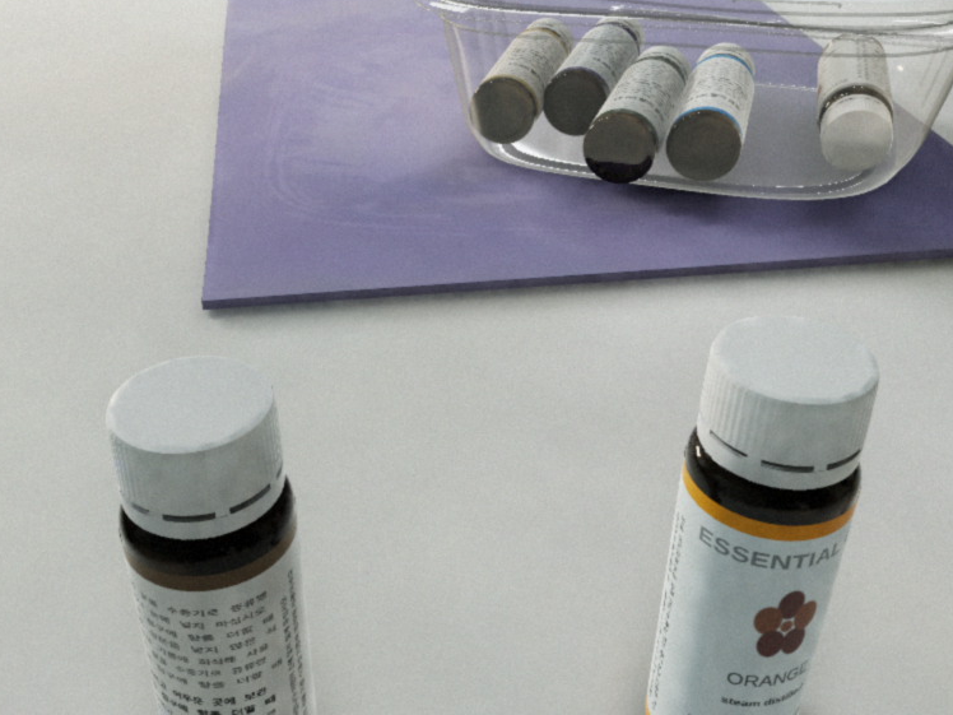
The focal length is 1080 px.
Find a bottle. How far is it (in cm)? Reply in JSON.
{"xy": [614, 172], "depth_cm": 35.1}
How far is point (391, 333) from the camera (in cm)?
29.3
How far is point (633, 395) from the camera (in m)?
0.266
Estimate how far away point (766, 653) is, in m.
0.156
